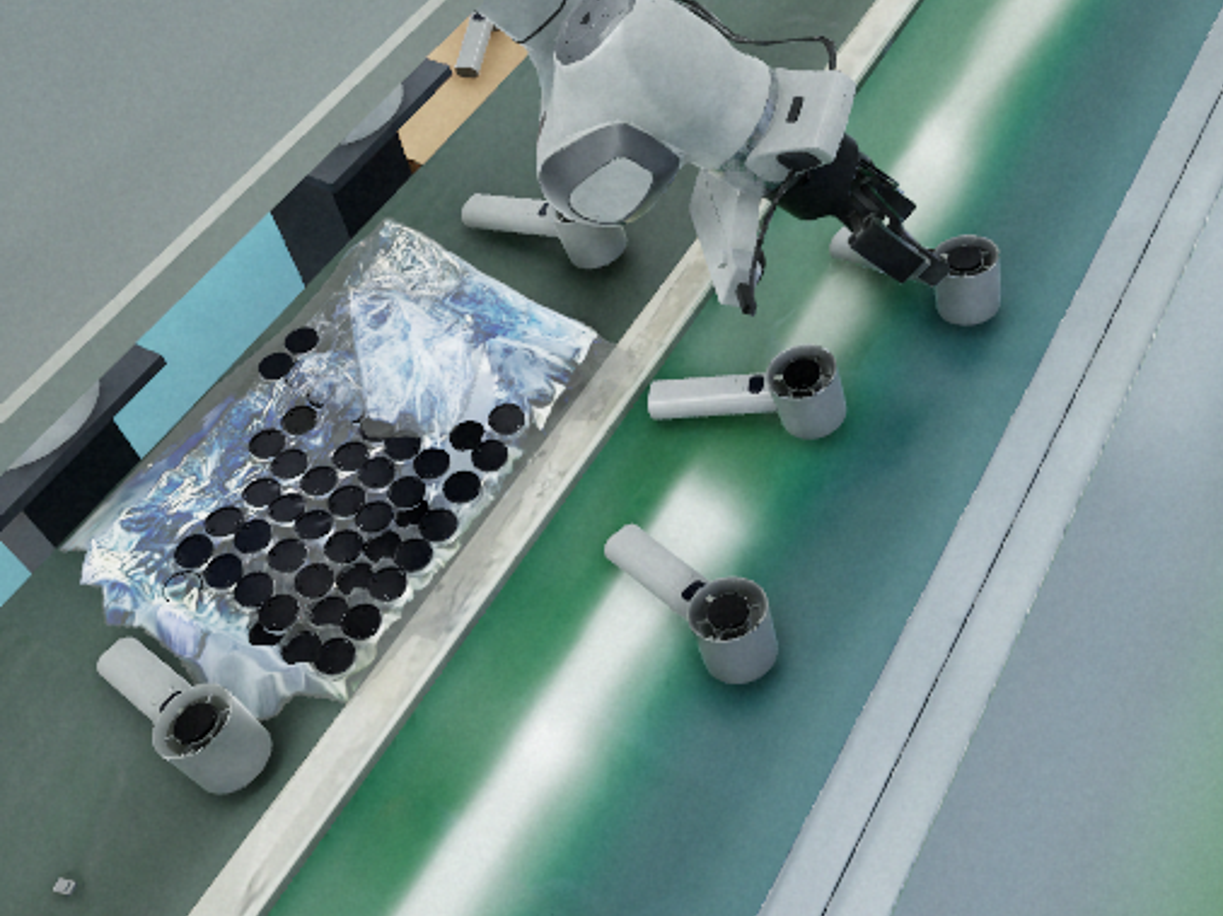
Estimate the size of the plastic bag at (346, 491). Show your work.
True size ≈ 40.8 cm
Opposite edges: (181, 665), (529, 299)
Size in pixels = √((529 - 181)² + (665 - 299)²) = 505 px
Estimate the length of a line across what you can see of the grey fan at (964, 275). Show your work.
True size ≈ 7.6 cm
Opposite edges: (960, 237), (971, 323)
Size in pixels = √((971 - 960)² + (323 - 237)²) = 87 px
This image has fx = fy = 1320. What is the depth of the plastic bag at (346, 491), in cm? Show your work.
Depth = focal length · true size / size in pixels = 1320 · 40.8 / 505 = 106.6 cm
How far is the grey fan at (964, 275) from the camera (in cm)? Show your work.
Depth = focal length · true size / size in pixels = 1320 · 7.6 / 87 = 115.3 cm
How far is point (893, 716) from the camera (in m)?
0.928
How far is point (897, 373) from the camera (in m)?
1.118
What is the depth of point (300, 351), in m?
1.150
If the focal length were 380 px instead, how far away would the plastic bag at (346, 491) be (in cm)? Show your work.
Depth = focal length · true size / size in pixels = 380 · 40.8 / 505 = 30.7 cm
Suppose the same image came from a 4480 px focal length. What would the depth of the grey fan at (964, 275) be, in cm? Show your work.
Depth = focal length · true size / size in pixels = 4480 · 7.6 / 87 = 391.4 cm
